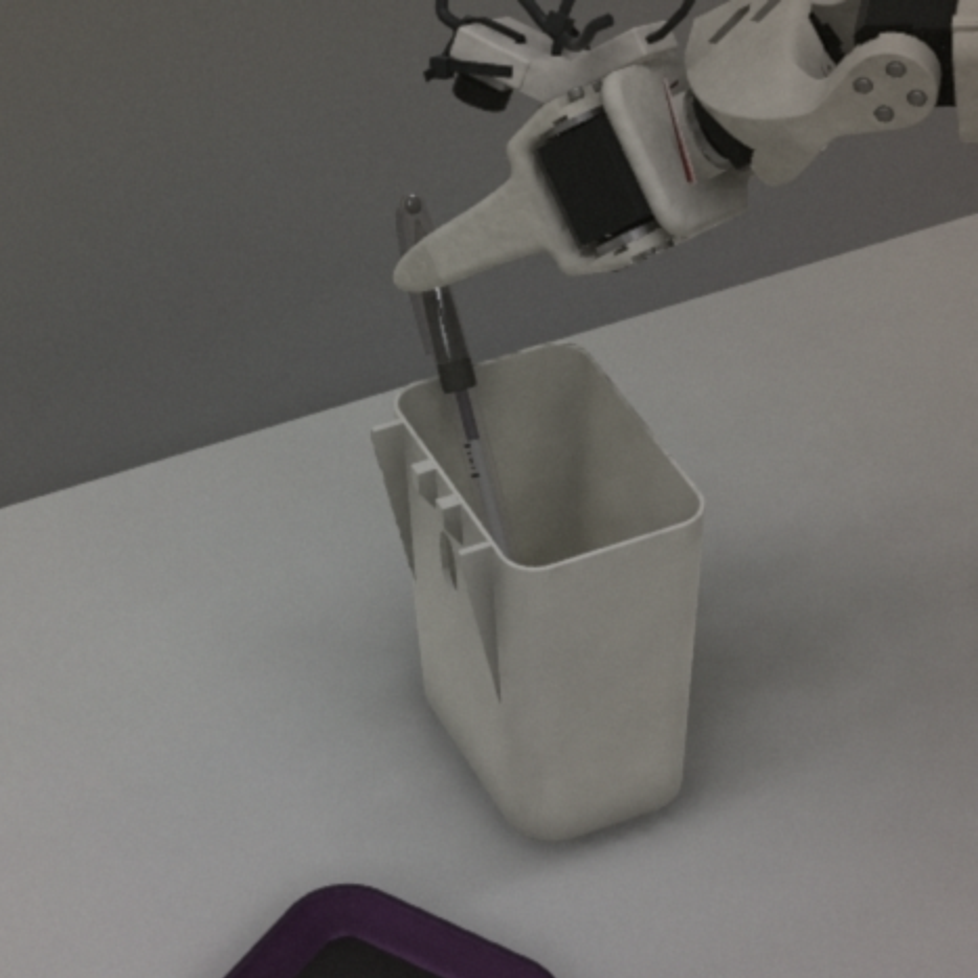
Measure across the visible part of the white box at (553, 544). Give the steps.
Physical size ~ 13.8 cm
Opposite edges: (513, 354), (614, 824)
Size in the image = sqrt((614 - 513)**2 + (824 - 354)**2) = 481 px
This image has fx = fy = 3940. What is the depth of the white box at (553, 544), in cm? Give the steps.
Depth = focal length * physical size / size in the image = 3940 * 13.8 / 481 = 113.0 cm
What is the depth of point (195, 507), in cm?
124.9
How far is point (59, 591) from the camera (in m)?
1.22
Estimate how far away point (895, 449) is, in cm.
125.3
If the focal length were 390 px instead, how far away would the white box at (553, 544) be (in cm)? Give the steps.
Depth = focal length * physical size / size in the image = 390 * 13.8 / 481 = 11.2 cm
